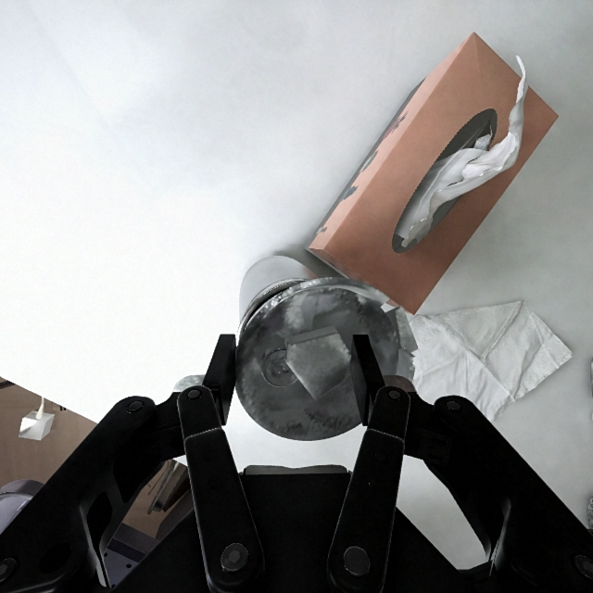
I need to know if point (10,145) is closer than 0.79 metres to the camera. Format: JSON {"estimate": true}
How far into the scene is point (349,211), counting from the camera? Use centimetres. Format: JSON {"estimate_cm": 31.5}
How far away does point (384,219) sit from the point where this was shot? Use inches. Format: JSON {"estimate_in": 12.5}
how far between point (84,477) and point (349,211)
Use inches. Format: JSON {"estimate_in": 11.0}
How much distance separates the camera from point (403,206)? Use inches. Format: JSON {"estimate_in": 12.5}
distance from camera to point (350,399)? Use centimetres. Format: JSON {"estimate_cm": 17.6}
